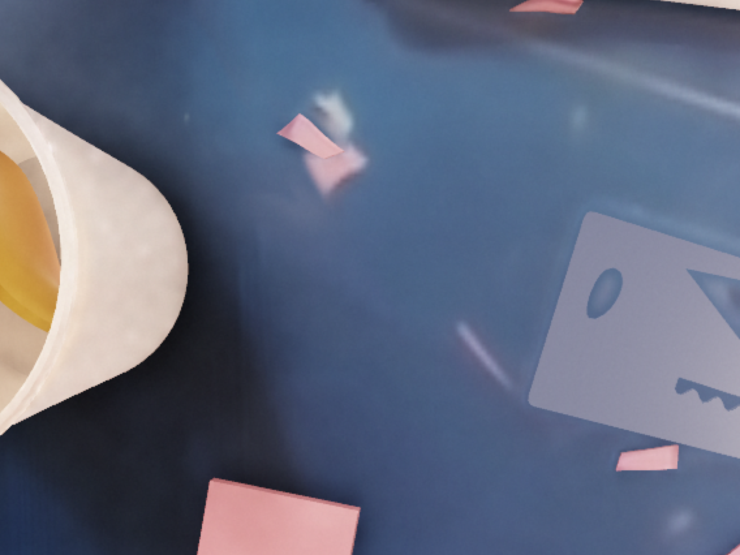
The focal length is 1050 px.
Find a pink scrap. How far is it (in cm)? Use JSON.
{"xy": [319, 147], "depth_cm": 23.7}
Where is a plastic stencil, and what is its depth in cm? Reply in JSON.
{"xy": [622, 371], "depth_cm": 23.4}
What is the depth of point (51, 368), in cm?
16.8
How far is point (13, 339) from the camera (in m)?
0.242
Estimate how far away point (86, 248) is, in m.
0.176
